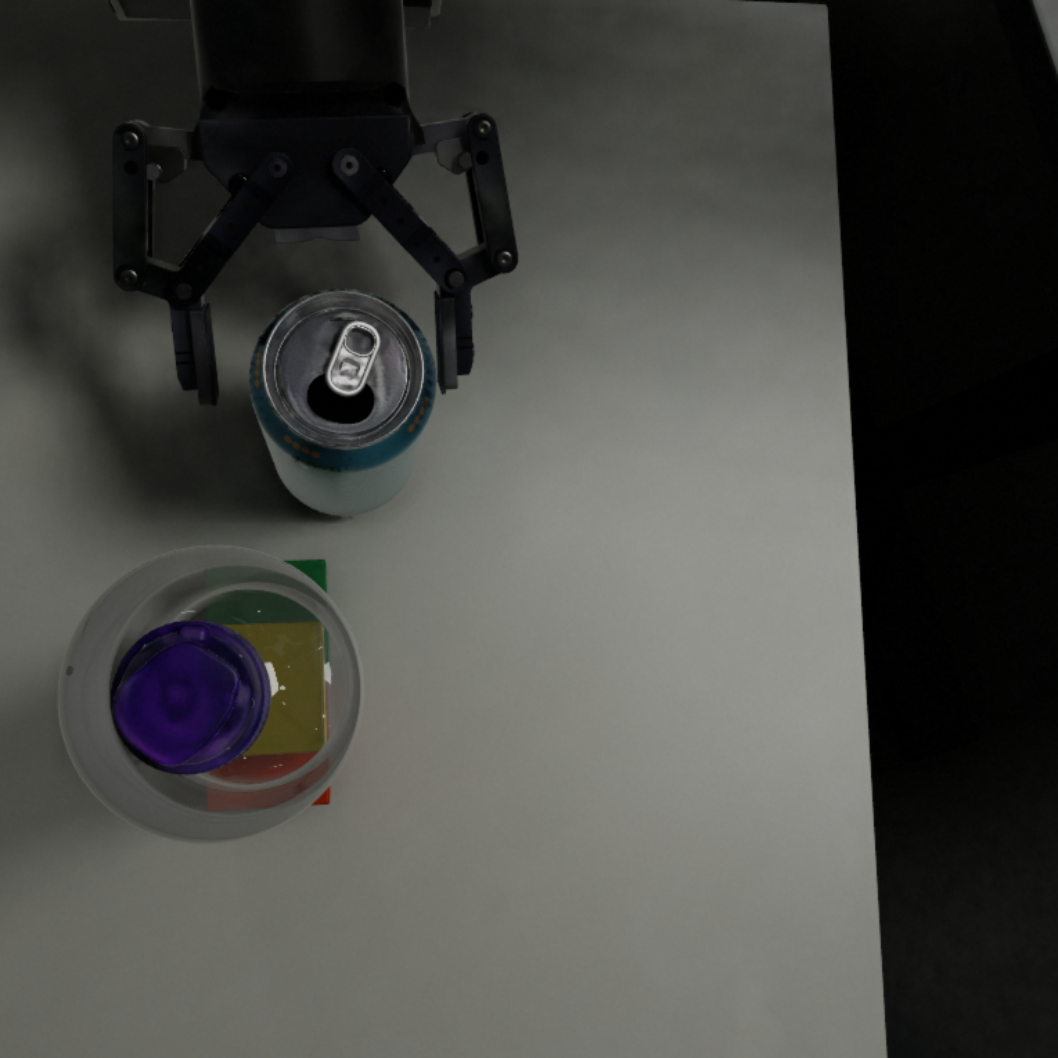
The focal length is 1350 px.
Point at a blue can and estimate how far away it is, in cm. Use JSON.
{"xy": [333, 356], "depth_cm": 45.4}
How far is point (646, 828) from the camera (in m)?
0.62
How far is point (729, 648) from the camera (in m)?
0.64
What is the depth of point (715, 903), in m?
0.62
